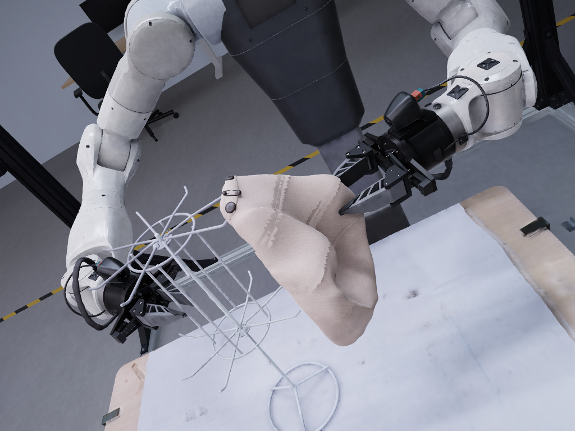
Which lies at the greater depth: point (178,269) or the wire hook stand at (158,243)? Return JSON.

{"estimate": "point (178,269)"}

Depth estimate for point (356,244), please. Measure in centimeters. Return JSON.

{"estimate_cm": 60.3}

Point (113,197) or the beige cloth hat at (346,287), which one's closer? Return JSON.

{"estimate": "beige cloth hat at (346,287)"}

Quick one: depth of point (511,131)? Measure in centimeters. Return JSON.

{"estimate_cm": 60.9}

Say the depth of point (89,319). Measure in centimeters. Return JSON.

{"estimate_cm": 67.8}

